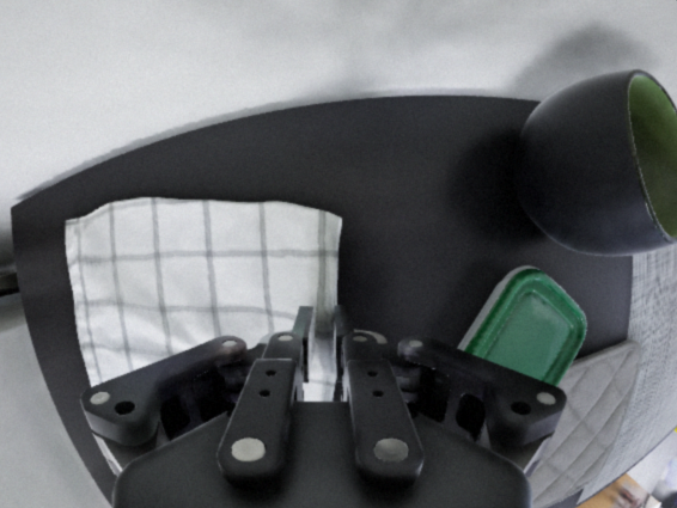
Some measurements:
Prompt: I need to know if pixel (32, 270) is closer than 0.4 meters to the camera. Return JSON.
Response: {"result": true}

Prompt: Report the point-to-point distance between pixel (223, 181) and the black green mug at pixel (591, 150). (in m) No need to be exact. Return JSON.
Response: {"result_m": 0.20}

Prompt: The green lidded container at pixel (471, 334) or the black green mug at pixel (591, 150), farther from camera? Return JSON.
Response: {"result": "green lidded container"}

